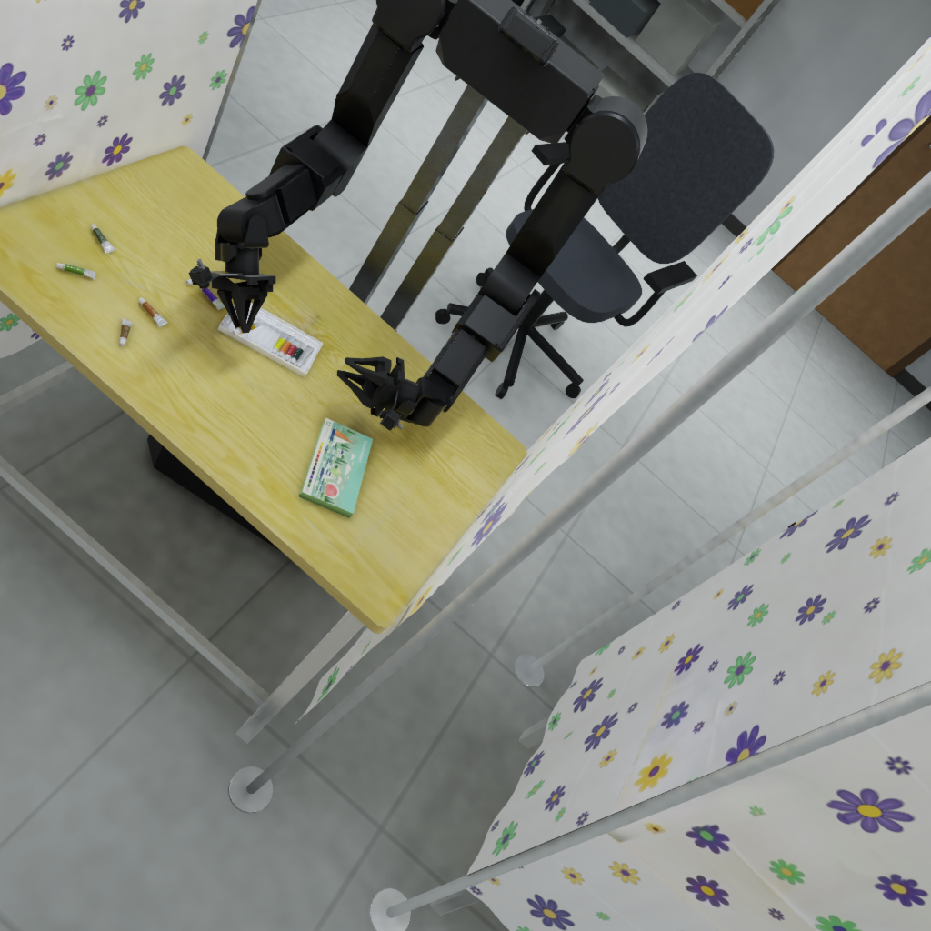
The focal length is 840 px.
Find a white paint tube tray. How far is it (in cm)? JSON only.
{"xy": [273, 331], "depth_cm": 163.5}
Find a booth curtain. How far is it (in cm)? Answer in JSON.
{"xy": [818, 177], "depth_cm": 96.4}
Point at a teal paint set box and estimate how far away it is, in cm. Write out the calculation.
Pixel: (334, 491)
Edge pixels: (310, 459), (363, 476)
Span in the image = √((363 - 310)² + (476 - 459)²) = 56 px
Real span ≈ 10.2 cm
Depth = focal length × real span / span in the image = 840 × 10.2 / 56 = 153.0 cm
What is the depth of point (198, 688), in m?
1.934
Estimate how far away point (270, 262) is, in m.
1.747
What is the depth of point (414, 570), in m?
1.489
